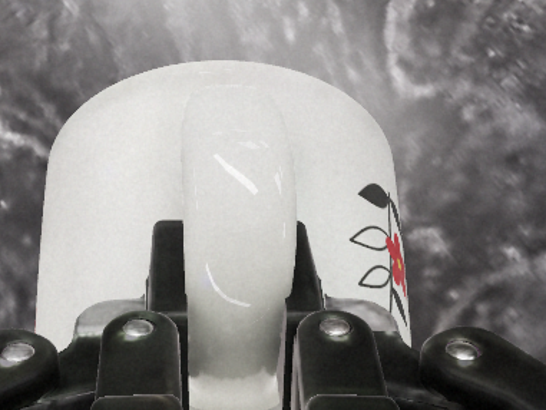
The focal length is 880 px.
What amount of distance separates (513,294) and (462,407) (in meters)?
0.212

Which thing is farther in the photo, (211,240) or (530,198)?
(530,198)

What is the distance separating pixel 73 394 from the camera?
0.130 m

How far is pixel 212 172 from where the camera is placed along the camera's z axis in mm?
147

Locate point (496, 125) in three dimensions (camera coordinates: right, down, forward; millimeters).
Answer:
(85, -31, 346)

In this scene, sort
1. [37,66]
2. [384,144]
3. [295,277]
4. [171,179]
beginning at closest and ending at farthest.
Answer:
[295,277], [171,179], [384,144], [37,66]

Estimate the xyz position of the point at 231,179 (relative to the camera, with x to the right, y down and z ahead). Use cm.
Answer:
(-0.7, -0.4, 14.7)

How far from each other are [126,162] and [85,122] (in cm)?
2.4

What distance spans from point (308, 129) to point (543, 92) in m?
0.168

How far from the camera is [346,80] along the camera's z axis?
1.131 feet

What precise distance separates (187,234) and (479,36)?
236 millimetres

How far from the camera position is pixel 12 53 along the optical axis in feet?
1.107

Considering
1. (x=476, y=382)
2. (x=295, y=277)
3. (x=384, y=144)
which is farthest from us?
(x=384, y=144)

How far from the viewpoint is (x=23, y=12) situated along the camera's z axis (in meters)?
0.341

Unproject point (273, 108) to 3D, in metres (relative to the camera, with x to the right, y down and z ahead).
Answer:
(0.000, -0.017, 0.159)

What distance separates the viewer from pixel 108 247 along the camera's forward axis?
19.7 cm

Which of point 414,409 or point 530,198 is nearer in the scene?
point 414,409

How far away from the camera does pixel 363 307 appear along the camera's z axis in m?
0.154

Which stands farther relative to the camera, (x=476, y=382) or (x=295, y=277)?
(x=295, y=277)

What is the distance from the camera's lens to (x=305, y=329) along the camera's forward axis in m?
0.137

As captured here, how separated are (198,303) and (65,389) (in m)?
0.028

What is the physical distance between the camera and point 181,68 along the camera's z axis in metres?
0.218

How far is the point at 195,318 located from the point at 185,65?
88 mm
